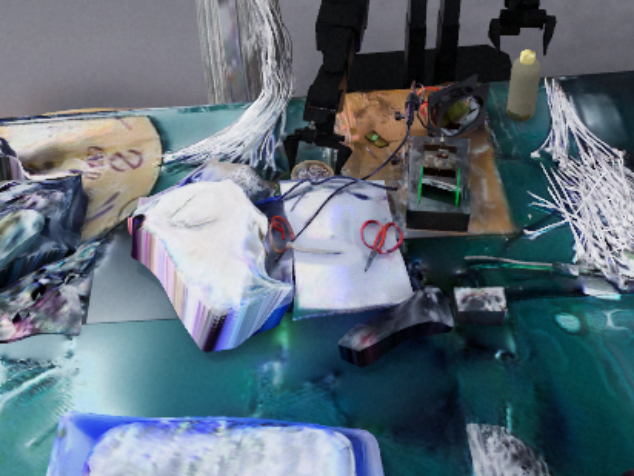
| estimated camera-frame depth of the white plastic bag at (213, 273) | 1.7 metres |
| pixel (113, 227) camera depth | 2.0 metres |
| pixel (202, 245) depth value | 1.7 metres |
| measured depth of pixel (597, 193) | 1.9 metres |
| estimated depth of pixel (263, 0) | 2.2 metres |
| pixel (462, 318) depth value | 1.8 metres |
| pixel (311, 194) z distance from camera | 1.9 metres |
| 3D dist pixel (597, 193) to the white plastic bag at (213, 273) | 0.8 metres |
